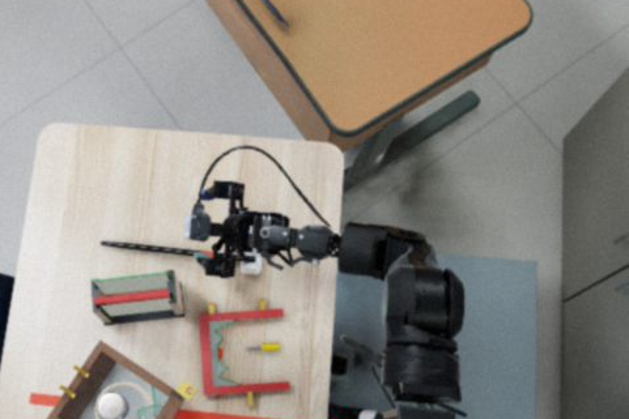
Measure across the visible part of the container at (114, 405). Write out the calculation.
Physical size ≈ 4.9 cm
Endpoints: (98, 414), (126, 400)
Size in pixels = sqrt((126 - 98)^2 + (414 - 400)^2) = 31 px
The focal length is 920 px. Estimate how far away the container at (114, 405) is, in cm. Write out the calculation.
Depth = focal length * physical size / size in pixels = 920 * 4.9 / 31 = 145.4 cm
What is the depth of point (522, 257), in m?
2.419
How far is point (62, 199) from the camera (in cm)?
178.2
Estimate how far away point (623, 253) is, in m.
1.935
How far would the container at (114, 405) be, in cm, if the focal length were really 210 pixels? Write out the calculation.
Depth = focal length * physical size / size in pixels = 210 * 4.9 / 31 = 33.2 cm
